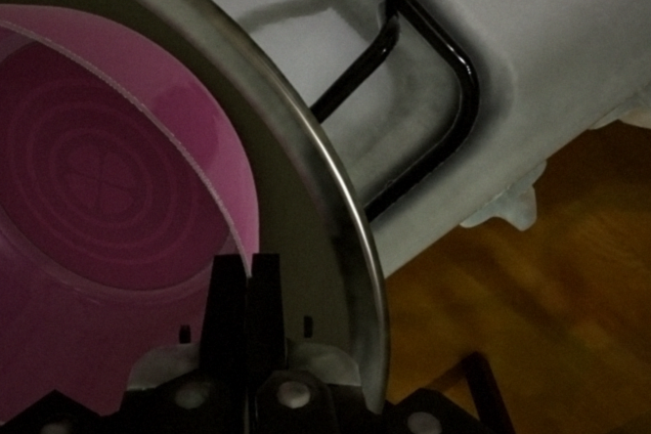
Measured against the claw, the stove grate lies right.
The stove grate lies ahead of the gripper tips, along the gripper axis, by 7.5 cm.
